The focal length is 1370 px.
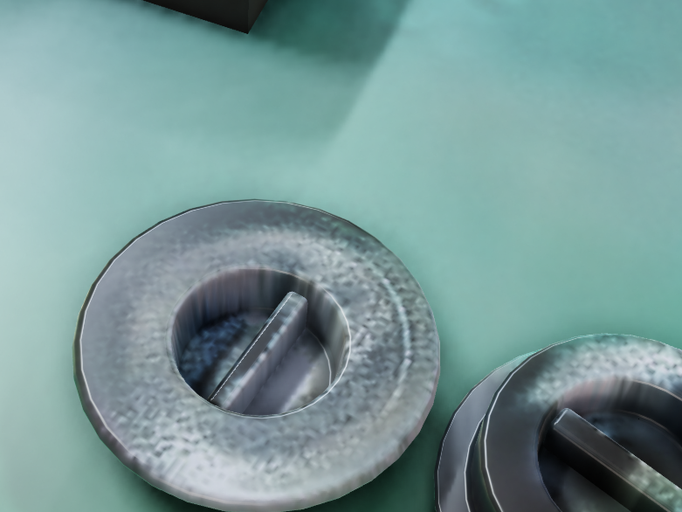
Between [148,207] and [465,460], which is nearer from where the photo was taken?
[465,460]

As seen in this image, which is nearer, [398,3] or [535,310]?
[535,310]

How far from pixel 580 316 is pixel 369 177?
0.048m

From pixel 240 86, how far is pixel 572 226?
7.2 cm

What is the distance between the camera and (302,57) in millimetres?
280

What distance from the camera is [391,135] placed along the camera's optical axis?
269 mm

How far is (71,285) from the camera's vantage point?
242 millimetres

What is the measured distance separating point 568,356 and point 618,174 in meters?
0.058

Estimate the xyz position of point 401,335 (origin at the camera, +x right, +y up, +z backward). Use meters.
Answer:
(0.010, -0.013, -0.222)

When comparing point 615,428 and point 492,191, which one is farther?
point 492,191

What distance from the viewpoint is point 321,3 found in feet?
0.951

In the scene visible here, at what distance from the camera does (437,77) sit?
0.917 ft

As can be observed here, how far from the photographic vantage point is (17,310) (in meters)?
0.238

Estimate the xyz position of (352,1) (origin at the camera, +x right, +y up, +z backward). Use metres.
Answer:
(0.002, 0.054, -0.291)

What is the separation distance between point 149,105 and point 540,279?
0.083 meters

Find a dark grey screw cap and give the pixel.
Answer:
(260, 407)

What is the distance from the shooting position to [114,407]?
0.210 metres

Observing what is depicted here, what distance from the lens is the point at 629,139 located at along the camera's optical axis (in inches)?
10.76
